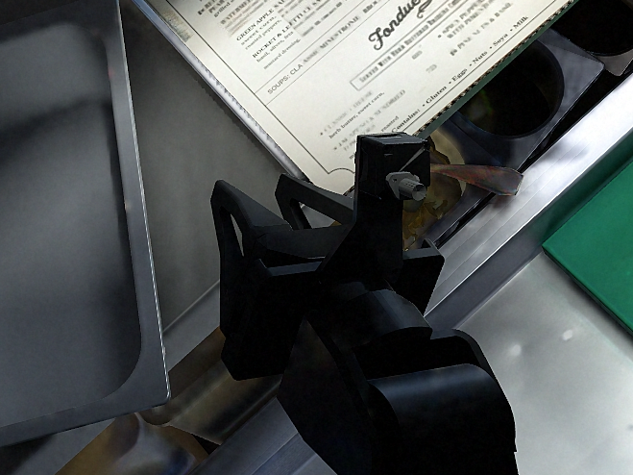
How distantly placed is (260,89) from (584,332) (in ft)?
1.454

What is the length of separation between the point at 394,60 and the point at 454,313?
405mm

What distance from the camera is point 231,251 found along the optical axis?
86.8 cm

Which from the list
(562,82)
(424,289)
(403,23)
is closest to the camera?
(424,289)

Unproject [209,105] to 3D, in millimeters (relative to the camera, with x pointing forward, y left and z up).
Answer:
(1046, 64, 79)

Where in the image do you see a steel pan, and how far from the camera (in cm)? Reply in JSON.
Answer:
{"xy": [10, 234], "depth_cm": 104.8}

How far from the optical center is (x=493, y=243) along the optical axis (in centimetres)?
134.3

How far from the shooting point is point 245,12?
1.038 meters

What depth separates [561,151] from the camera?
135.5cm

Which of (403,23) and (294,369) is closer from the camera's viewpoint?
(294,369)

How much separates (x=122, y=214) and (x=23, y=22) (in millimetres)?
127

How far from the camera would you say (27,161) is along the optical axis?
1.066 meters

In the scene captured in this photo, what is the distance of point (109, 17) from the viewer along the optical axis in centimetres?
101.1

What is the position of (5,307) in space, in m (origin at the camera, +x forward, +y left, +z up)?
(1.029, 0.183, -0.041)

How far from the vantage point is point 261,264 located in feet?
2.611

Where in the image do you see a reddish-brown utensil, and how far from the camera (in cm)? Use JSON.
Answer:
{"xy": [492, 182], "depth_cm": 133.0}

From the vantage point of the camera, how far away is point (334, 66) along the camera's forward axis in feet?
3.298

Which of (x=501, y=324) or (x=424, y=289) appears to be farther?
(x=501, y=324)

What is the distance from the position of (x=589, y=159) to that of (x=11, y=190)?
0.490m
